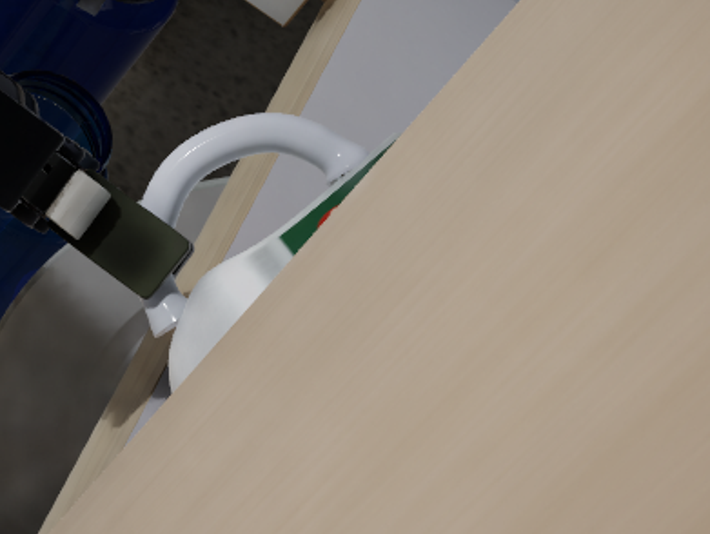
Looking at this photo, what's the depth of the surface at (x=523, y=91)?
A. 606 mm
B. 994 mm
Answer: A
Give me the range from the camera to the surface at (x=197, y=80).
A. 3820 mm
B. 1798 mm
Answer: B
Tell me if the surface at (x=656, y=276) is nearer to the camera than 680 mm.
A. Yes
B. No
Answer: A
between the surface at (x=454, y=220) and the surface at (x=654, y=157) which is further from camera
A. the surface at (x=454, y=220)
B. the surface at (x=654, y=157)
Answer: A
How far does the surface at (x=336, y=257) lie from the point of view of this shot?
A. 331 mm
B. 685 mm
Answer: B
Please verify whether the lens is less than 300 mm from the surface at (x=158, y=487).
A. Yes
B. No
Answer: B
